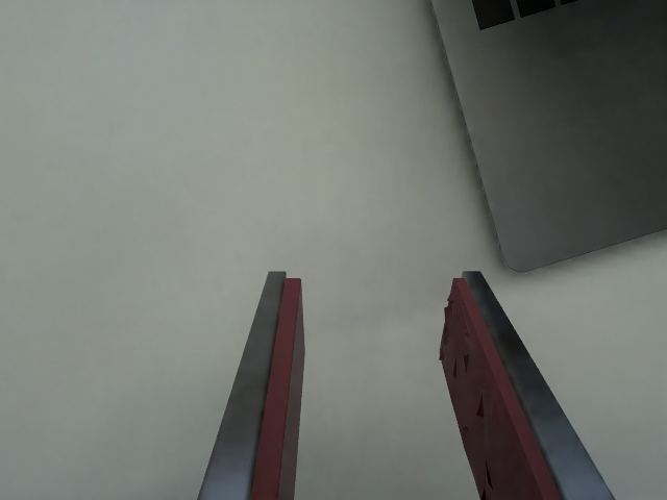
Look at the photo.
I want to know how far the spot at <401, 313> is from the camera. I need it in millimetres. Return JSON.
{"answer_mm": 199}

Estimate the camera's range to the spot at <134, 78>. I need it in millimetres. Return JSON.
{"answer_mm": 195}

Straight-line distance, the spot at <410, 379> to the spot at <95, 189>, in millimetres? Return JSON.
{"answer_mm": 173}

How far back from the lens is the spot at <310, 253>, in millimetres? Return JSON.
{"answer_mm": 198}

